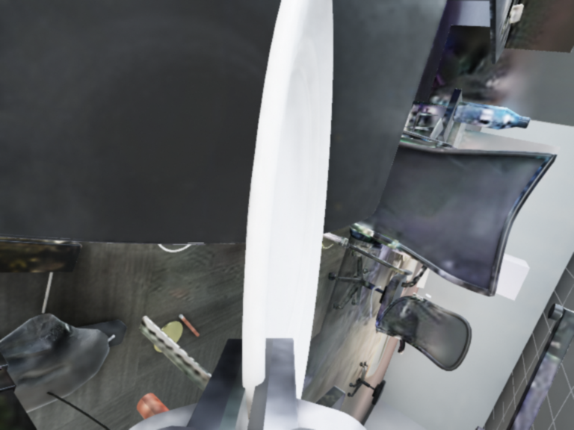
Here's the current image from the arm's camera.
The chair at (447, 231) lies at roughly 41.2 inches from the camera.
The point at (67, 173) lies at roughly 3.9 inches from the camera.
The white plate at (273, 247) lies at roughly 4.3 inches from the camera.
